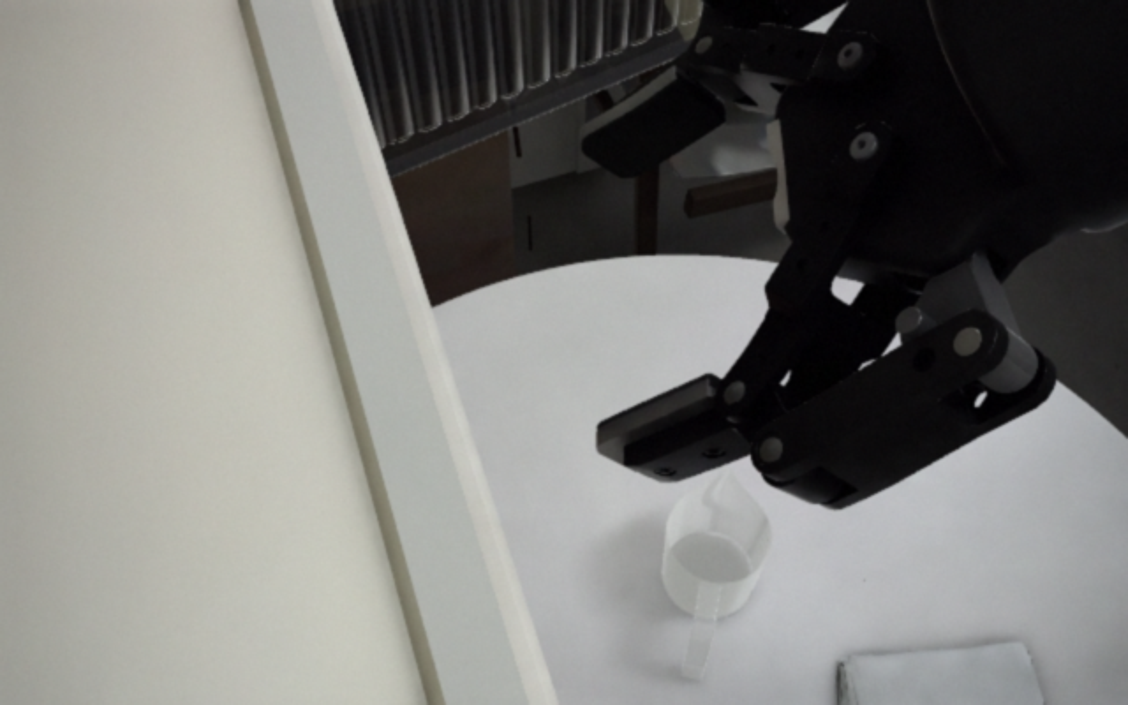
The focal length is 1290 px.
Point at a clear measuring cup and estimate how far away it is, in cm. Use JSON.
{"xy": [705, 549], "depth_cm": 102.8}
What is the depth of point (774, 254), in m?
2.076
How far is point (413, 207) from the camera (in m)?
1.644
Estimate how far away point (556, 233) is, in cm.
209.7
